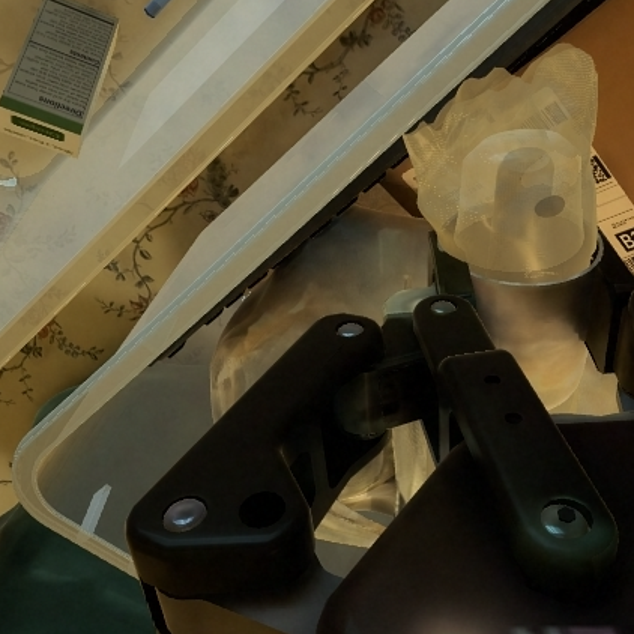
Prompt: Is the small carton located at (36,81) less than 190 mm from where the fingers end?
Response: no

